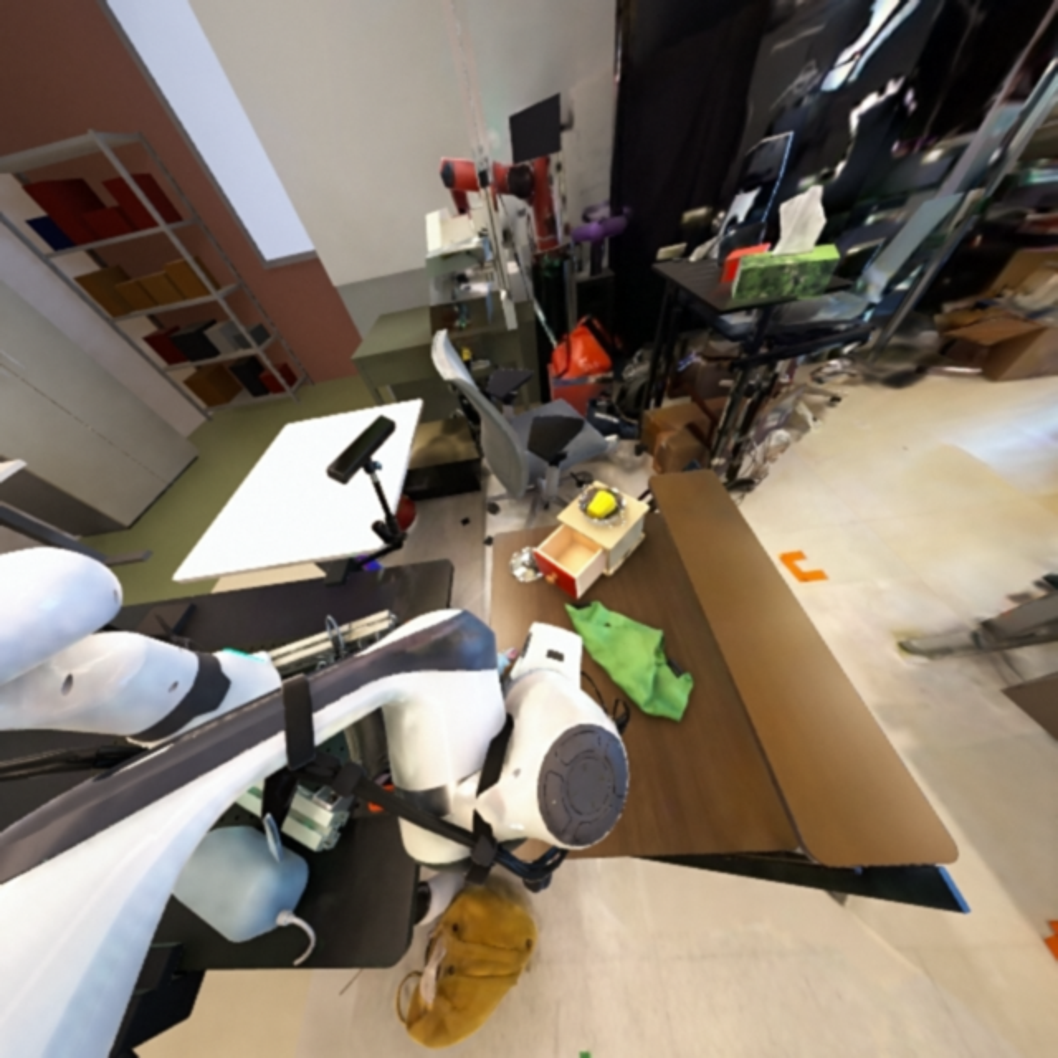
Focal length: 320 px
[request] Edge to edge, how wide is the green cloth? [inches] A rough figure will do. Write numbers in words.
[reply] five inches
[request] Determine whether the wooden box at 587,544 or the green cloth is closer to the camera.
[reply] the green cloth
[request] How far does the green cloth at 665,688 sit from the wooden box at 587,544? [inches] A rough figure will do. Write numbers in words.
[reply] thirteen inches
